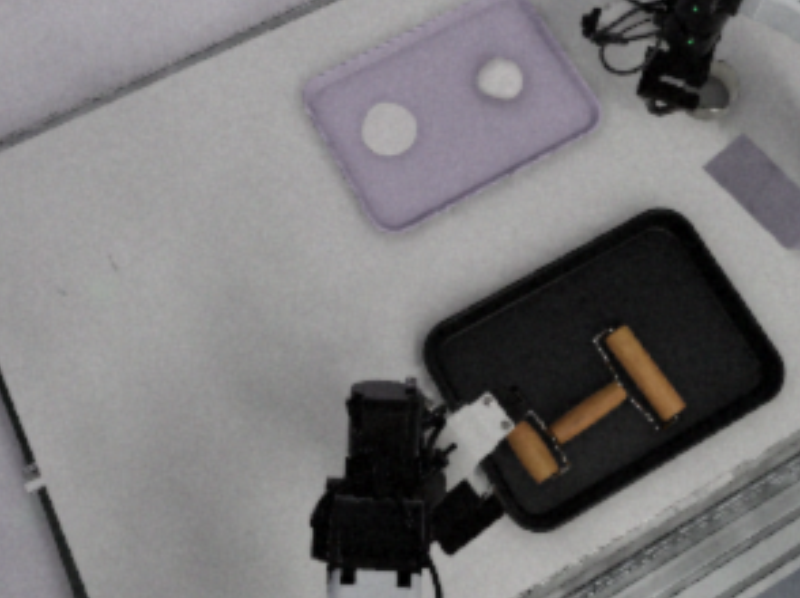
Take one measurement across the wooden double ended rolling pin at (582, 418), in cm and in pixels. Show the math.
Physical size ≈ 17.8 cm
Edge pixels: (522, 463), (655, 365)
Apparent size = √((655 - 522)² + (463 - 365)²) = 165 px
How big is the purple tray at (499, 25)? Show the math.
Physical size ≈ 31.3 cm
Edge pixels: (337, 166), (562, 47)
Apparent size = √((562 - 337)² + (166 - 47)²) = 255 px
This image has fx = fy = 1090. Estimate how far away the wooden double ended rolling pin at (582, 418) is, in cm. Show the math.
Distance = focal length · physical size / apparent size = 1090 · 17.8 / 165 = 117.6 cm
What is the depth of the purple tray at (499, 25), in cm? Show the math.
Distance = focal length · physical size / apparent size = 1090 · 31.3 / 255 = 133.8 cm
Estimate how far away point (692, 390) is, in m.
1.18
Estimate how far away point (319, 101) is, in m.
1.30
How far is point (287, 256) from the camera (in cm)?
123.2
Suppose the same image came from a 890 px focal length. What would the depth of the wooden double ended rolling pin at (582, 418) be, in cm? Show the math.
Distance = focal length · physical size / apparent size = 890 · 17.8 / 165 = 96.0 cm
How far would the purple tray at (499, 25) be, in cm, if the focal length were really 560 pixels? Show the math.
Distance = focal length · physical size / apparent size = 560 · 31.3 / 255 = 68.7 cm
